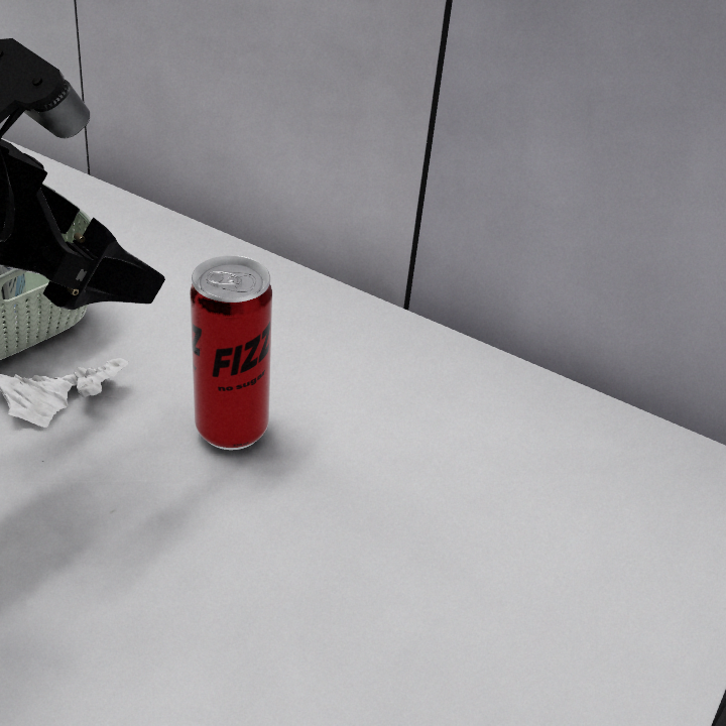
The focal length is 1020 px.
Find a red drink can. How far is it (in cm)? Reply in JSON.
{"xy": [246, 328], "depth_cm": 70.5}
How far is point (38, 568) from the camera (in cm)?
68.0
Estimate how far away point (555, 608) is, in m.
0.690
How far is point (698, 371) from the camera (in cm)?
84.1
